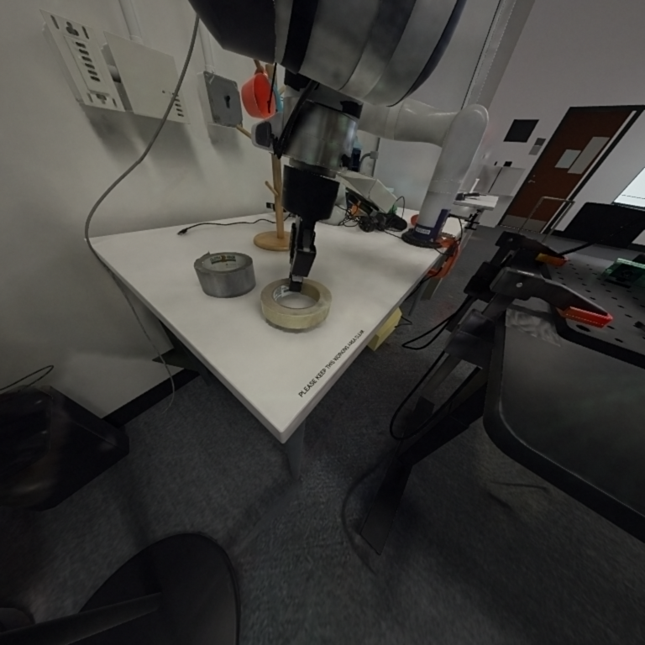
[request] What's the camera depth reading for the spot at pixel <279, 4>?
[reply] ~4.0 inches
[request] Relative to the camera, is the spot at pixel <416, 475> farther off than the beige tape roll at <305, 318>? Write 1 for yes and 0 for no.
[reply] 1
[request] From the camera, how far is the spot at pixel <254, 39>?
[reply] ~4.5 inches
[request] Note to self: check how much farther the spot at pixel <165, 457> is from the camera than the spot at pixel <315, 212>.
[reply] ~20.0 inches
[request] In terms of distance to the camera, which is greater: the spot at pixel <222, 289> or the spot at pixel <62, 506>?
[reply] The spot at pixel <62, 506>
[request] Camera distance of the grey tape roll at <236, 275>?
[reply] ~13.3 inches
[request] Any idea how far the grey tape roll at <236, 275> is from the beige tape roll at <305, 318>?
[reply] ~6.3 inches
